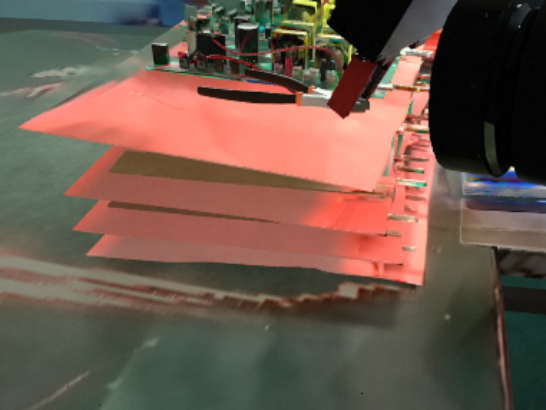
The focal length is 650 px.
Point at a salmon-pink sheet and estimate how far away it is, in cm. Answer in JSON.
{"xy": [363, 212], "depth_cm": 55.8}
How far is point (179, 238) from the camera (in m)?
0.588
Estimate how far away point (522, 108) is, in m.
0.193
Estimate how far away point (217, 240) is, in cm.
58.5
